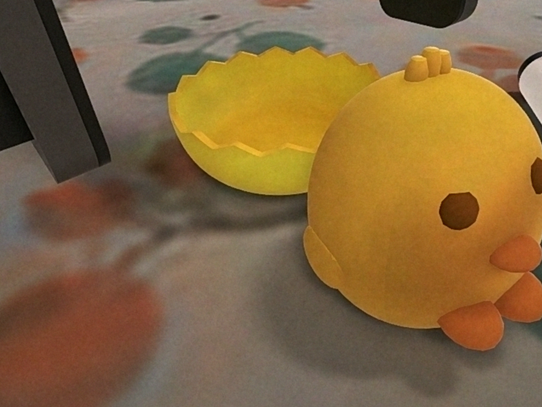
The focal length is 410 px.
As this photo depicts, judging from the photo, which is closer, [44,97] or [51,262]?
[44,97]

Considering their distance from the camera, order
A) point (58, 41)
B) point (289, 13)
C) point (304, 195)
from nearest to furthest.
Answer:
point (58, 41), point (304, 195), point (289, 13)

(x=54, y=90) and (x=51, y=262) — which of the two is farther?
(x=51, y=262)

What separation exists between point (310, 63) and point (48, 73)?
74 mm

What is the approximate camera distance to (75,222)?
0.282 ft

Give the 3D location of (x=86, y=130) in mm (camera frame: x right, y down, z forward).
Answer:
(-21, -9, 48)

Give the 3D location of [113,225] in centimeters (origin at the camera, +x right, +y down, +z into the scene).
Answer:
(-3.1, 0.4, 8.4)

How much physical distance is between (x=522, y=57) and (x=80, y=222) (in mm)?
143

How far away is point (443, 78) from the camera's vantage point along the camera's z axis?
0.048 meters

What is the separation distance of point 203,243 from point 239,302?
0.051ft

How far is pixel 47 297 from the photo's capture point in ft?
0.236

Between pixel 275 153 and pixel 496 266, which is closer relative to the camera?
pixel 496 266

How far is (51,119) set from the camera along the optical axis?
45 mm

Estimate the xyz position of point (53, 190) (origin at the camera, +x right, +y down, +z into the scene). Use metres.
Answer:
(-0.049, -0.003, 0.094)

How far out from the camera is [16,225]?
0.283 ft

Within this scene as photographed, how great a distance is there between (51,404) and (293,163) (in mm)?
50

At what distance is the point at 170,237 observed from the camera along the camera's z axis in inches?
3.17

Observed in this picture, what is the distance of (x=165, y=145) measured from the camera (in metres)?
0.106

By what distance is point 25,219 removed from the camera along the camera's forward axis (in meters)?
0.087

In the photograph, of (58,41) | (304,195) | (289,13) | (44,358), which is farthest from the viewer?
(289,13)

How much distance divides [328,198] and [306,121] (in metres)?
0.059

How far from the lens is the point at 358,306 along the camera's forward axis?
0.057 metres
